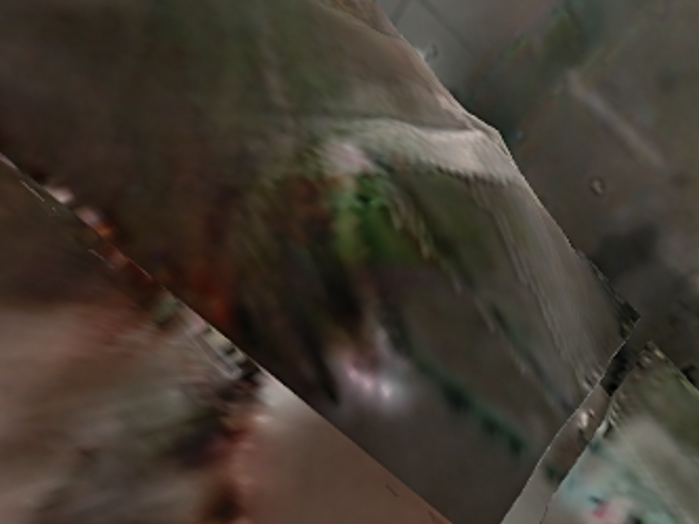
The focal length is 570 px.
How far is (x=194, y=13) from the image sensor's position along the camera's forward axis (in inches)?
4.09

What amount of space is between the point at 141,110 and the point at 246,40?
1.05 inches

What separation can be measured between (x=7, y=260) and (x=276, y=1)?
0.08 metres

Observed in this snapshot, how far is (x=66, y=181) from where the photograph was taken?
3.13 inches

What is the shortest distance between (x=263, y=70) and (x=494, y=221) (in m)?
0.05

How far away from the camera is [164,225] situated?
7.9cm

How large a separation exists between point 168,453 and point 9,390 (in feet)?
0.04

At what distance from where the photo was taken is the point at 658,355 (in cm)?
16.0

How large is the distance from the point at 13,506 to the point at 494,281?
0.292 ft

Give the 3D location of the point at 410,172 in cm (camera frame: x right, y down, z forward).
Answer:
(1.3, -1.8, 10.4)

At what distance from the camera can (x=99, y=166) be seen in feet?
0.27

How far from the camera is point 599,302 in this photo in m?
0.15

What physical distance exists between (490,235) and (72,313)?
3.15 inches

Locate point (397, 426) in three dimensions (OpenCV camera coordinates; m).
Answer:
(0.009, 0.024, 0.088)

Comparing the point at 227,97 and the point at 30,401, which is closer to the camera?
the point at 30,401

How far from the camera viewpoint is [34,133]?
0.08 meters

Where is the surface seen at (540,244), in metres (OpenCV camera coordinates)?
(0.046, -0.005, 0.128)

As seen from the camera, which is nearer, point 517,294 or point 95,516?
point 95,516

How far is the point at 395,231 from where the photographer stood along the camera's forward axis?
97 millimetres

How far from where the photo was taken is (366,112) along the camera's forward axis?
0.11m
